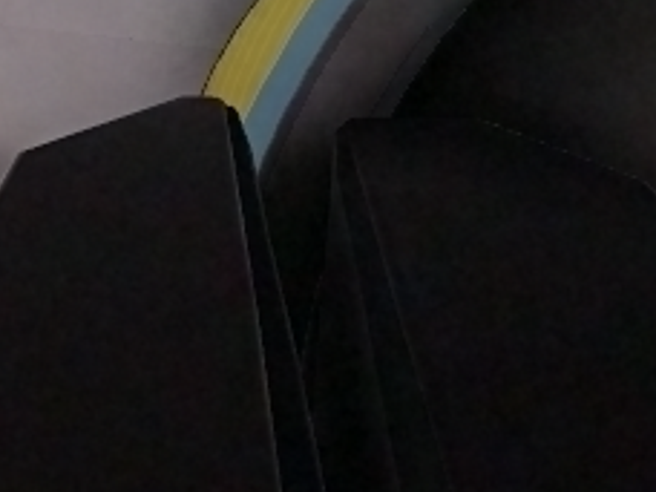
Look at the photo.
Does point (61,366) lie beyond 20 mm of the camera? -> yes
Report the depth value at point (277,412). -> The camera sees point (277,412) at a depth of 50 mm.
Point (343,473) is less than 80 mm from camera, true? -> yes
